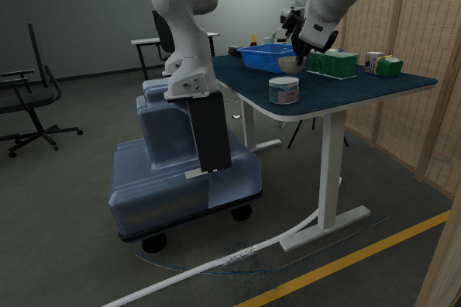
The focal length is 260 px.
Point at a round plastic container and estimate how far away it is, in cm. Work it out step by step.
Position in the image: (287, 93)
Opposite edges: (269, 94), (298, 94)
Span in the image = 298 − 269 = 29 px
Actual span ≈ 9.7 cm
Depth = focal length × actual span ÷ span in the image = 260 × 9.7 ÷ 29 = 87.0 cm
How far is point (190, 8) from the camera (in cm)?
87.5
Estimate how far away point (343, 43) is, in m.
2.193
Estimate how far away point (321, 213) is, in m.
1.312
